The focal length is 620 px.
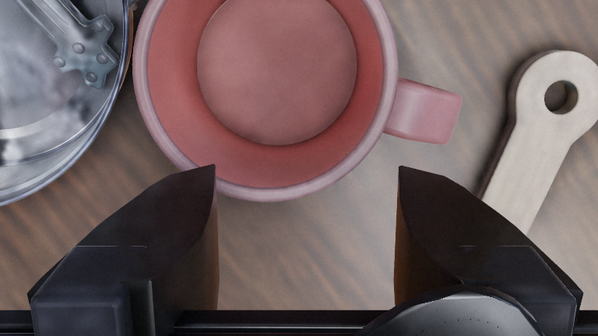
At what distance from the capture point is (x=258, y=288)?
0.640 ft

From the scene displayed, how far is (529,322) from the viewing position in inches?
2.62

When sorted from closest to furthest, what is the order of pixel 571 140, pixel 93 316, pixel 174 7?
pixel 93 316 < pixel 174 7 < pixel 571 140

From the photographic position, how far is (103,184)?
190 mm

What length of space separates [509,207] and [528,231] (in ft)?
0.051

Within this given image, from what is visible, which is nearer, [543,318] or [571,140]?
[543,318]

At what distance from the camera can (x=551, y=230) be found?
0.188 metres

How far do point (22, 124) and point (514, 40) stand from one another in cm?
14.5

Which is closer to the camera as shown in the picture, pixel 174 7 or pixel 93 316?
pixel 93 316

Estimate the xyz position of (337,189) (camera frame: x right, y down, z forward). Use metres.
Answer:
(0.012, 0.006, 0.188)

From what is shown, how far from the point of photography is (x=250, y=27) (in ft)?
0.577

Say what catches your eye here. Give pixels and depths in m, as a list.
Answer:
- wooden slotted spatula (545, 143): 0.175 m
- grey knife (85, 46): 0.171 m

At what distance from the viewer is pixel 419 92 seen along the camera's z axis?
5.46 inches

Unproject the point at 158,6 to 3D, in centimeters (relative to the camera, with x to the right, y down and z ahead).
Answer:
(-3.1, -3.5, 13.7)

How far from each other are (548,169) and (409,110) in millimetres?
60

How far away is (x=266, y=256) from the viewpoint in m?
0.193

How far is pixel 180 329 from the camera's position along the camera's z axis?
84 mm

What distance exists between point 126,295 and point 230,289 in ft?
0.404
